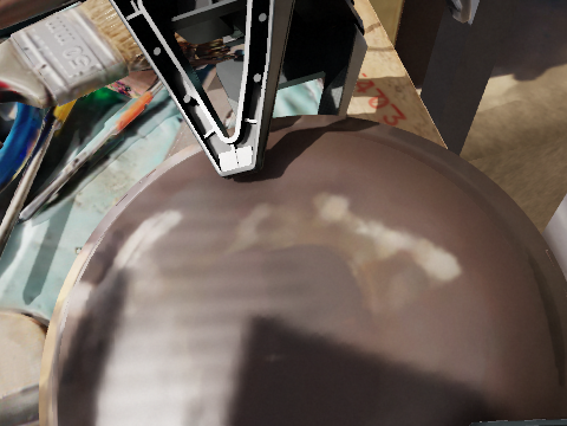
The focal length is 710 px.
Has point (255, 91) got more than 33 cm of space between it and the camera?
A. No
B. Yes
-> A.
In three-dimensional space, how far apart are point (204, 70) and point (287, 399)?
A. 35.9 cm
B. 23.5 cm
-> B.
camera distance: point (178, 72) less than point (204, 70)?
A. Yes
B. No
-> A.
